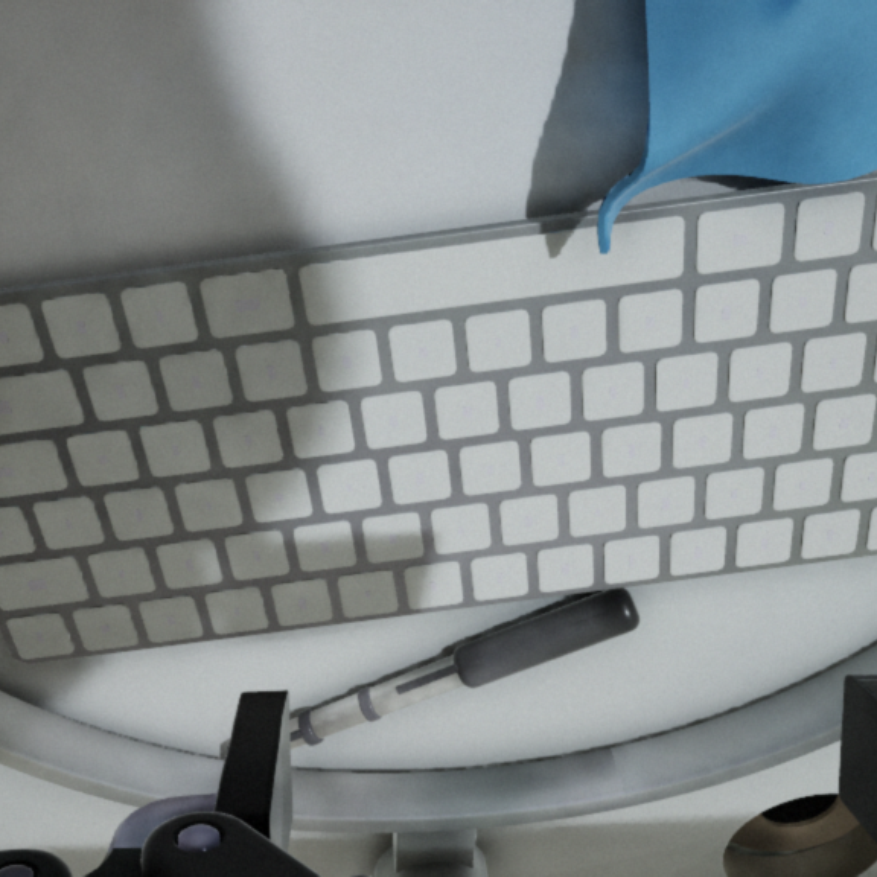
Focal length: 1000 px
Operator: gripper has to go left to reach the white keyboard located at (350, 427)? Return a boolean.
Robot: True
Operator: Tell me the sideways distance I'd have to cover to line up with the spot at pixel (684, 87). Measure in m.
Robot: right 0.031
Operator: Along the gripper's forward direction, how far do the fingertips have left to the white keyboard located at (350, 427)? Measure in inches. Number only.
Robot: 3.8
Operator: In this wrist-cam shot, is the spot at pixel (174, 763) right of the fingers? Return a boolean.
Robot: False
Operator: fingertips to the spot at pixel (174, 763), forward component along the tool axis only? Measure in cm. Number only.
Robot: 14.4
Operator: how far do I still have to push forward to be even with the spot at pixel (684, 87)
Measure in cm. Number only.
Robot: 4.4
